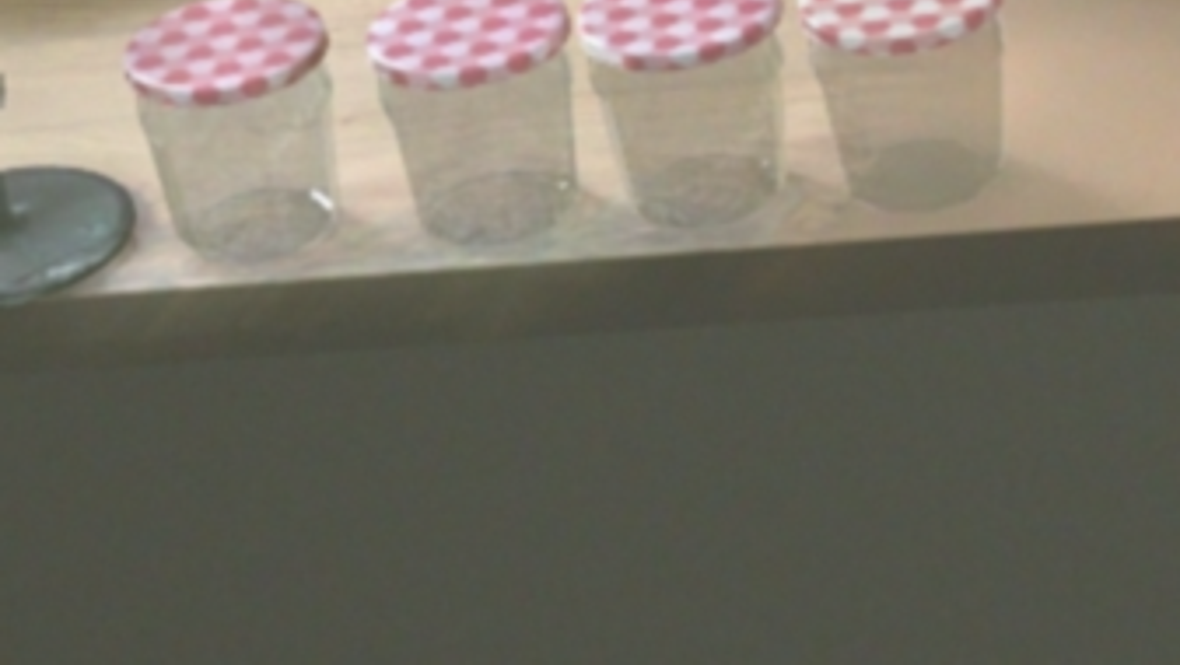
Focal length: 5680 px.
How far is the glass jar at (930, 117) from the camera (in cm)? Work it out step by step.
True size: about 7.6 cm
Edges: (830, 131), (1004, 108)
Apparent size = sqrt((1004 - 830)^2 + (131 - 108)^2) = 176 px
Distance from the camera = focal length * true size / apparent size = 5680 * 7.6 / 176 = 245.3 cm
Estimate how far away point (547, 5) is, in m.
2.462
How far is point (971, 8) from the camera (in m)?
2.413
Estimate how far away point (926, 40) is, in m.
2.400
